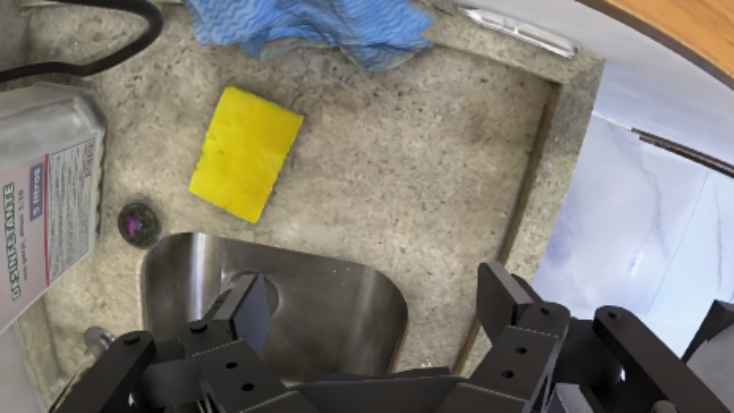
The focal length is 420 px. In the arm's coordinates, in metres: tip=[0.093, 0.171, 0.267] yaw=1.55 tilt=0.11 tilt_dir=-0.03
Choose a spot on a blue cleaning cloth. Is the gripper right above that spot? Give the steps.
Blue cleaning cloth: pixel (288, 15)
Going straight down, the gripper lands at: (363, 153)
Gap right in the picture ≈ -0.053 m
Gap up in the picture ≈ 0.127 m
Picture right, in the arm's axes = (cos(yaw), sin(yaw)) = (cos(1.55), sin(1.55)) = (0.021, 1.000)
Picture up, in the arm's axes = (-sin(yaw), cos(yaw)) = (-1.000, 0.021)
Move = gap right × picture right + gap up × picture up = -0.053 × (0.021, 1.000) + 0.127 × (-1.000, 0.021) = (-0.128, -0.050) m
Goal = tip + move = (0.093, 0.171) + (-0.128, -0.050) = (-0.035, 0.121) m
Length of the move = √((-0.128)² + (-0.050)²) = 0.137 m
Lined up (within 0.02 m)? 0.137 ≥ 0.02, so no
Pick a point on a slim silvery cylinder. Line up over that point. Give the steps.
Slim silvery cylinder: pixel (505, 26)
Going straight down, the gripper lands at: (363, 153)
Gap right in the picture ≈ 0.123 m
Gap up in the picture ≈ 0.113 m
Picture right, in the arm's axes = (cos(yaw), sin(yaw)) = (cos(1.55), sin(1.55)) = (0.021, 1.000)
Picture up, in the arm's axes = (-sin(yaw), cos(yaw)) = (-1.000, 0.021)
Move = gap right × picture right + gap up × picture up = 0.123 × (0.021, 1.000) + 0.113 × (-1.000, 0.021) = (-0.110, 0.125) m
Goal = tip + move = (0.093, 0.171) + (-0.110, 0.125) = (-0.017, 0.296) m
Length of the move = √((-0.110)² + 0.125²) = 0.167 m
Lined up before moving (within 0.02 m)? 0.167 ≥ 0.02, so no
